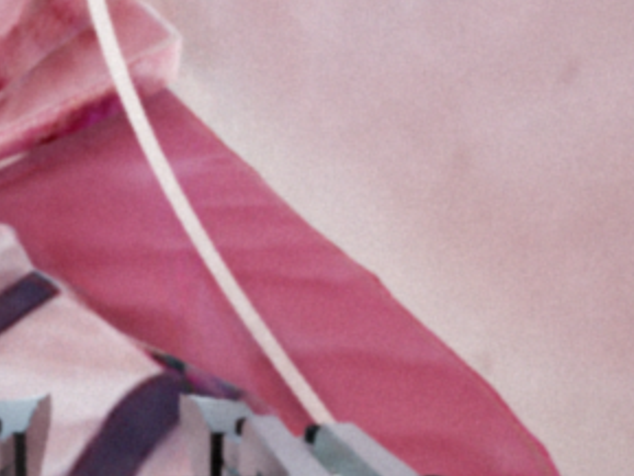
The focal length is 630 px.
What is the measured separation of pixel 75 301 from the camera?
0.245 meters

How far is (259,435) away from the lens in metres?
0.105

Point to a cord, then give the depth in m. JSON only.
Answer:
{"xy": [148, 134], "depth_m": 0.241}

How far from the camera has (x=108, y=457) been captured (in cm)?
21.1

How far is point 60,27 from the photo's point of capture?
32.6 centimetres

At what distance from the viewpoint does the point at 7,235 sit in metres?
0.258

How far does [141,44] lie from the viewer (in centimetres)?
34.6

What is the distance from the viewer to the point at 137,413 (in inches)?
8.46

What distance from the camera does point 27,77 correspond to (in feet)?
1.027
